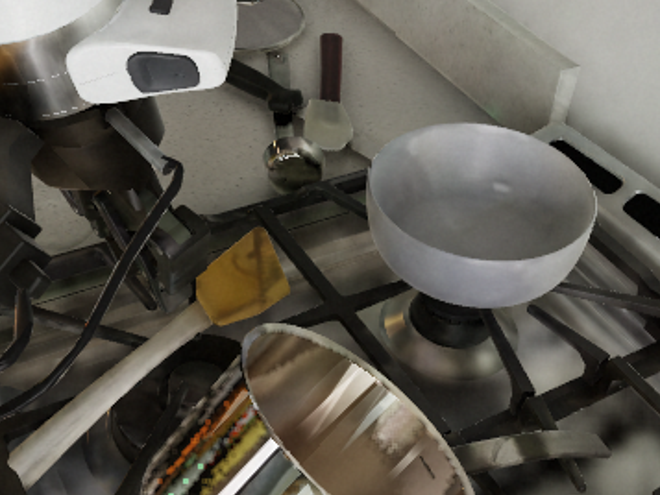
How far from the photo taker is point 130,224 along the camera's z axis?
20.93 inches

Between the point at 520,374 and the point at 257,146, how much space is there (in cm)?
38.4

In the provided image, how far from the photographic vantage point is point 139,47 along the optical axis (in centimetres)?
42.9

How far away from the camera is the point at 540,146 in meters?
0.801

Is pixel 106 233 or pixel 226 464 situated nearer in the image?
pixel 226 464

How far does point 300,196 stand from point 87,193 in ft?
1.020

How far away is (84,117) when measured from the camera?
46.4 cm

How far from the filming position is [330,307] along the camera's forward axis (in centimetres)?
73.0

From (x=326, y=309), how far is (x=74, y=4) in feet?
1.189

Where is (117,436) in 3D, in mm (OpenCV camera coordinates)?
(-147, 131, 692)

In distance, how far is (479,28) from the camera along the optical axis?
101.6 centimetres

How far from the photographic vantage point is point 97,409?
0.635m

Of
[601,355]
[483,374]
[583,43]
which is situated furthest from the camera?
[583,43]

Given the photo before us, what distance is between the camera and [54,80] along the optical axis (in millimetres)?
433

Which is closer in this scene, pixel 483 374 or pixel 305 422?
pixel 305 422

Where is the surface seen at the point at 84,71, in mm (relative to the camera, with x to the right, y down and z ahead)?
(-107, -77, 432)

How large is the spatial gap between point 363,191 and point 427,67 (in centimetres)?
27.5

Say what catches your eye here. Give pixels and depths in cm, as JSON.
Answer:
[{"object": "steel scoop", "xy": [291, 170], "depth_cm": 87.4}, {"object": "yellow spatula", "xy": [235, 270], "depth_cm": 73.7}, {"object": "grey bowl", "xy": [531, 222], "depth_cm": 81.4}]
